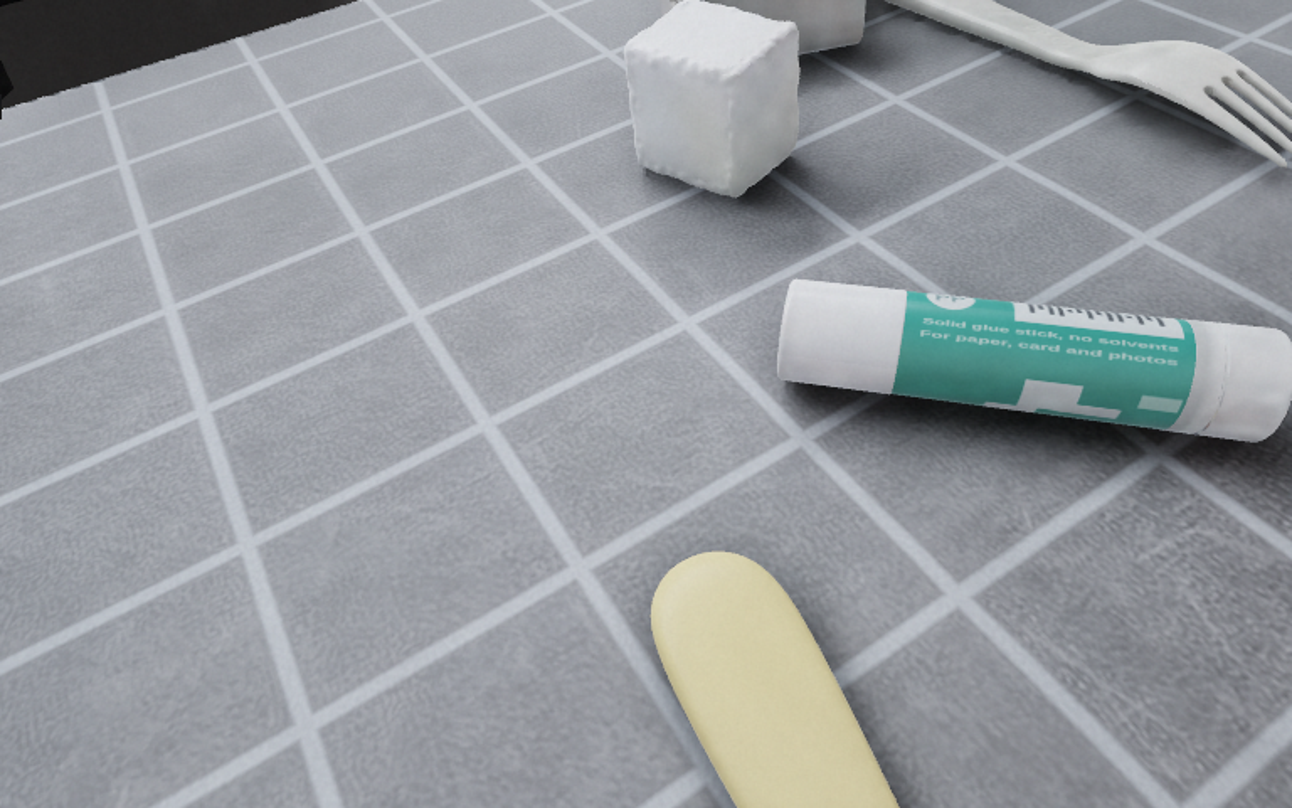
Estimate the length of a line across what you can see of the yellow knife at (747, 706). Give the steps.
Real size ≈ 2.1 cm
Edges: (696, 733), (829, 664)
Size in the image = √((829 - 696)² + (733 - 664)²) = 150 px
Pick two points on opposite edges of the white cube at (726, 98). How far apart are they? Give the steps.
Real size ≈ 4.0 cm
Edges: (629, 98), (796, 98)
Size in the image = 796 - 629 = 167 px
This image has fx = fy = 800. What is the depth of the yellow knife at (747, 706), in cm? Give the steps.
Depth = focal length × real size / size in the image = 800 × 2.1 / 150 = 11.2 cm
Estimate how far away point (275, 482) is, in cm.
15.3
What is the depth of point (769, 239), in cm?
18.7
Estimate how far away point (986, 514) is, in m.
0.135
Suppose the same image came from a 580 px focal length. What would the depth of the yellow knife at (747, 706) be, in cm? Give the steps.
Depth = focal length × real size / size in the image = 580 × 2.1 / 150 = 8.1 cm
